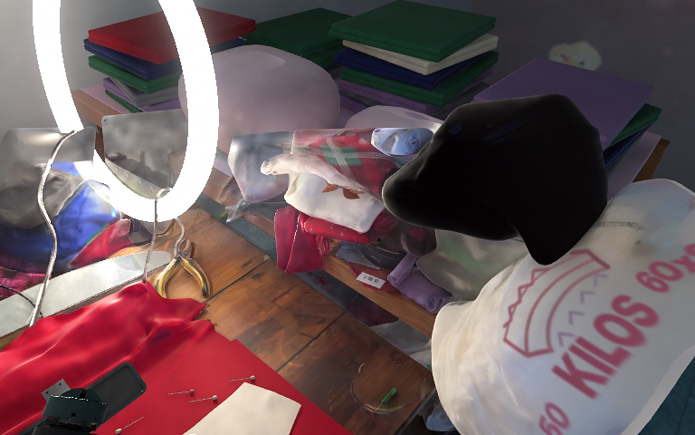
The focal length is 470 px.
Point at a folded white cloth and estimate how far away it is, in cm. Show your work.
Location: (327, 194)
Opposite edges: (267, 158), (370, 226)
Size in pixels = sqrt((370 - 267)^2 + (226 - 158)^2) = 123 px
Actual size ≈ 17.8 cm
Depth = focal length * actual size / size in pixels = 470 * 17.8 / 123 = 68.0 cm
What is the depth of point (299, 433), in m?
0.662
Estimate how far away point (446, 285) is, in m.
0.693
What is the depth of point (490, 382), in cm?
50.4
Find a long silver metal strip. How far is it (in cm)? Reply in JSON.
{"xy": [83, 279], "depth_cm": 83.9}
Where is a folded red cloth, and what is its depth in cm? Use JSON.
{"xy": [304, 247], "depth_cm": 78.1}
